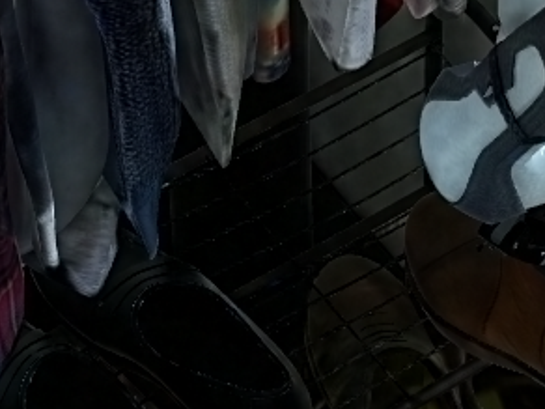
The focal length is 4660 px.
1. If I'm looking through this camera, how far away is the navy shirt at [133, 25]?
About 2.97 metres.
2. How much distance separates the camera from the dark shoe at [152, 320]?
About 3.52 metres.
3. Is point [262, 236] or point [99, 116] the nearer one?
Point [99, 116].
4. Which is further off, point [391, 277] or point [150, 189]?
Point [391, 277].
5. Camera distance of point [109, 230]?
About 3.18 metres.
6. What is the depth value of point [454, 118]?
About 2.86 metres.
